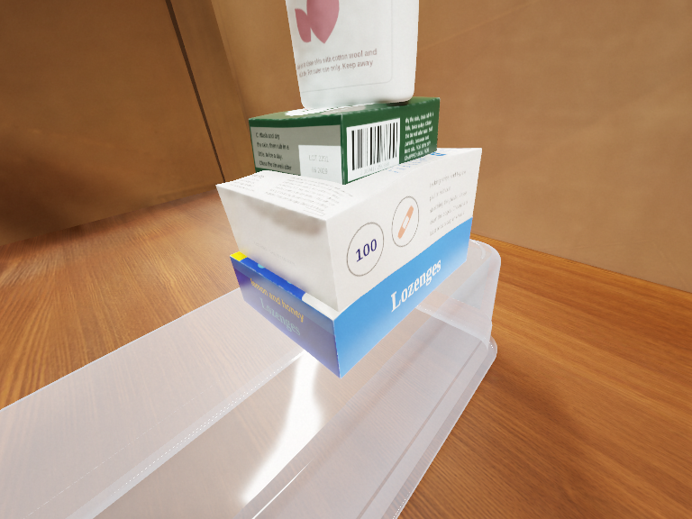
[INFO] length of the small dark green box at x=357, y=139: 8.6 cm
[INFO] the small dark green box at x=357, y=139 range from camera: 9.6 cm
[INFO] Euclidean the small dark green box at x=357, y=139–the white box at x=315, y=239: 3.8 cm
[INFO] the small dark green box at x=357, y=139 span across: 2.8 cm
